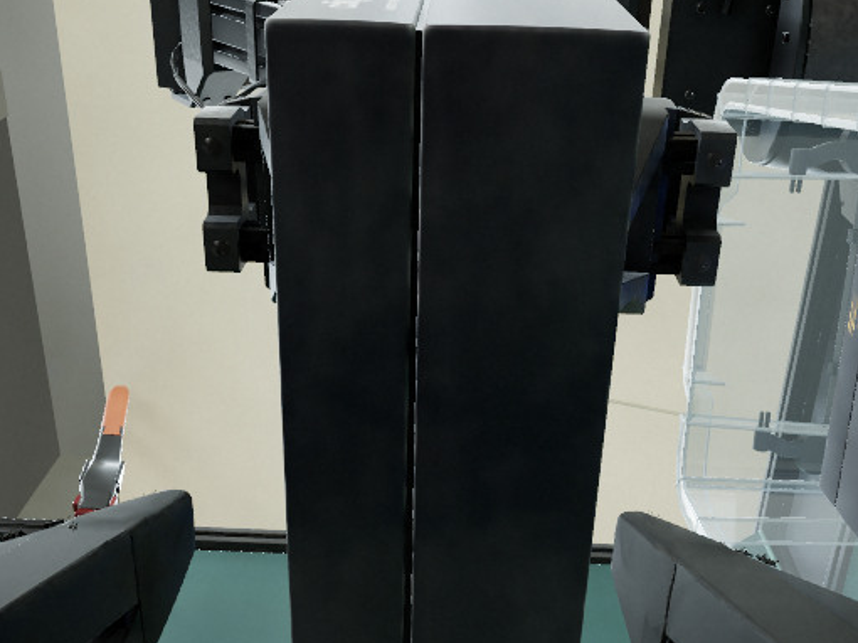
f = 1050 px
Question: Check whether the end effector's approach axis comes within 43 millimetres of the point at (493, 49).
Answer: No.

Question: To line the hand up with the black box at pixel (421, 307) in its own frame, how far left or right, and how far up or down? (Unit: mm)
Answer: Right: 3 millimetres; up: 31 millimetres.

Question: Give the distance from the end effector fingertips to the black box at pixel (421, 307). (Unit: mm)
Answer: 33 millimetres.

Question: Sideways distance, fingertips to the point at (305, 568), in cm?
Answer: Left: 1.8 centimetres.

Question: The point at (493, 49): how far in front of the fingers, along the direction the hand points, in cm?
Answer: 1.0 centimetres.

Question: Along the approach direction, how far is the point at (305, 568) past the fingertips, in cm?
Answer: 1.0 centimetres.

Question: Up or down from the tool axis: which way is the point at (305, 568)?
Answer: Down.

